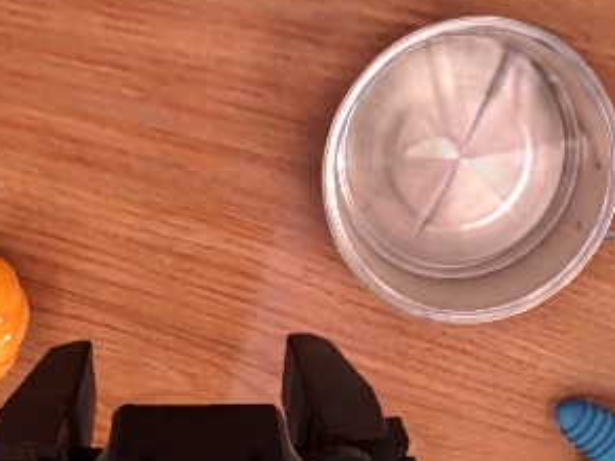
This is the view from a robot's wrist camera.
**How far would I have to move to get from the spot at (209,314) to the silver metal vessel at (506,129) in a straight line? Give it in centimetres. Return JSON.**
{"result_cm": 13.0}

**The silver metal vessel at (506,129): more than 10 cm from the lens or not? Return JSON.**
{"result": true}

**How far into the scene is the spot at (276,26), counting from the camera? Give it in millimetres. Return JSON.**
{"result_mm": 200}

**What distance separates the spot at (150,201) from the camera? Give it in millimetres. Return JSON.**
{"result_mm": 222}

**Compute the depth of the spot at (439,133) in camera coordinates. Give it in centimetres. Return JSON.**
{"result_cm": 21.5}

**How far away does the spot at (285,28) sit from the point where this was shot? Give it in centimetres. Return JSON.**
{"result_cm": 20.0}

